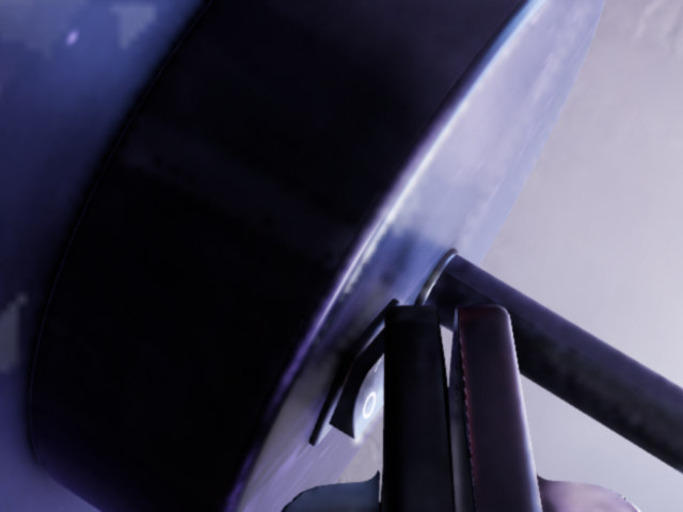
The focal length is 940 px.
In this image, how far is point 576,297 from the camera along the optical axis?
0.320m

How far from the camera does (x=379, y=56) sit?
10.8 cm

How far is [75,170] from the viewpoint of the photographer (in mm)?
106

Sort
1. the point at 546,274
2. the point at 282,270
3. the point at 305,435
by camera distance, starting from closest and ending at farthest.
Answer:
the point at 282,270 → the point at 305,435 → the point at 546,274

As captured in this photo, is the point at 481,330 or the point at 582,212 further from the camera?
the point at 582,212

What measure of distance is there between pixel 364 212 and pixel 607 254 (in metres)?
0.226

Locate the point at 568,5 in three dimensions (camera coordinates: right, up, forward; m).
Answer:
(0.032, 0.035, 0.133)

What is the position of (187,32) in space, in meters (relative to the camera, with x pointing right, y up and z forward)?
(-0.018, 0.026, 0.110)

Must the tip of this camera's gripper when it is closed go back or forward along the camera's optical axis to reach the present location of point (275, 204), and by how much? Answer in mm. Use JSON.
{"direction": "back", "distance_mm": 24}

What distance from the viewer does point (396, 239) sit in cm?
11.5

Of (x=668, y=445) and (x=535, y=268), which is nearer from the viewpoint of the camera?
(x=668, y=445)

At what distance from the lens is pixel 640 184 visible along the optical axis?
303 mm

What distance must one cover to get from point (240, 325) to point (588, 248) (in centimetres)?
22.8

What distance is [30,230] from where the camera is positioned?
10.5 centimetres

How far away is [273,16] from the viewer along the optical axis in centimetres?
10.9

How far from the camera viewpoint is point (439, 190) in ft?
0.401

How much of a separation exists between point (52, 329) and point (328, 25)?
4.9 cm

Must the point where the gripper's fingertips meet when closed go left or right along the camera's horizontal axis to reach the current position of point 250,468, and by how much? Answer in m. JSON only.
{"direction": "left", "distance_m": 0.024}

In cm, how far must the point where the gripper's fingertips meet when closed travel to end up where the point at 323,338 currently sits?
2.5

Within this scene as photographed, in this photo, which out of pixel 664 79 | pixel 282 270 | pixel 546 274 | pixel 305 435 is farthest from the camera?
pixel 546 274

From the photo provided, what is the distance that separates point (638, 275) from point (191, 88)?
234mm

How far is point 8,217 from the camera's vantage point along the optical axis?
0.328ft

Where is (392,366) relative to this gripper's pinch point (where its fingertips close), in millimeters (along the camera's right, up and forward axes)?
(-7, 0, -15)

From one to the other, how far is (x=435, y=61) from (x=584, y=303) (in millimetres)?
227

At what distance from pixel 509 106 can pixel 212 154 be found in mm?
49

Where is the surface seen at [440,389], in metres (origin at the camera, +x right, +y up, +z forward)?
(0.012, -0.016, 0.110)
